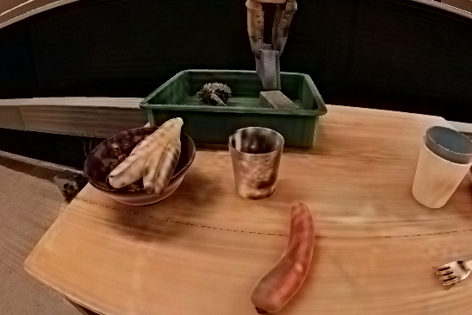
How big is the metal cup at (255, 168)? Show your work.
Actual size ≈ 10.1 cm
Edges: (255, 127), (255, 200)
Apparent size = 200 − 127 = 73 px
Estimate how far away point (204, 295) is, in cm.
20.9
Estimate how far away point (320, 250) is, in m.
0.268
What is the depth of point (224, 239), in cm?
27.7
